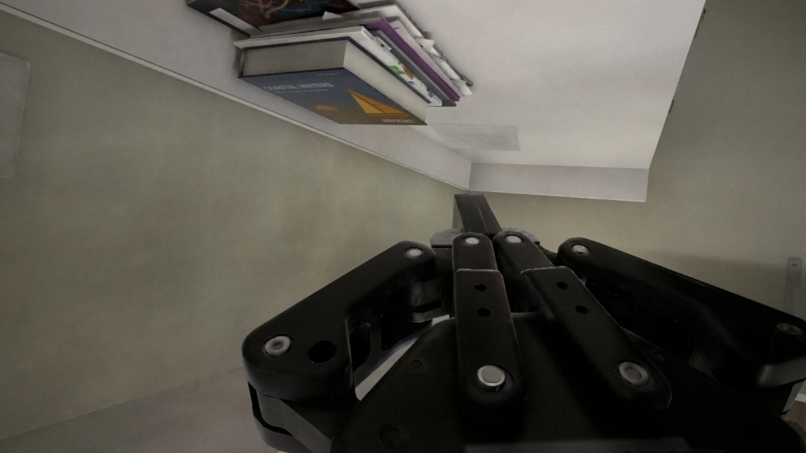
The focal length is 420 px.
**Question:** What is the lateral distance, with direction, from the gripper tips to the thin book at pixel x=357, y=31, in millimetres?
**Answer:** Approximately 70 mm left.

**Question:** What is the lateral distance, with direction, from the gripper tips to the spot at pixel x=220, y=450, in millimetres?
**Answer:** Approximately 221 mm left.

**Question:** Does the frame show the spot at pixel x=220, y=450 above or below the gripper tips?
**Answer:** In the frame, the spot at pixel x=220, y=450 is below the gripper tips.

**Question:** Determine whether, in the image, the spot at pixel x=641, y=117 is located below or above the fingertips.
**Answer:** In the image, the spot at pixel x=641, y=117 is above the fingertips.

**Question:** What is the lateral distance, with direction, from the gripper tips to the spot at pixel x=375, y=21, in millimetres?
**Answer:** Approximately 49 mm left.

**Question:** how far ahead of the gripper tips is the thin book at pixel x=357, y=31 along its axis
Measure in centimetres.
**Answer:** Around 39.4 cm forward.

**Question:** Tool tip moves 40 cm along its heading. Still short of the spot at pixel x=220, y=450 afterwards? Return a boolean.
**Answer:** false

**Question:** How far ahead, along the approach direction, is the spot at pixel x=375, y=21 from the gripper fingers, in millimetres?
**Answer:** Roughly 398 mm ahead of the tips.

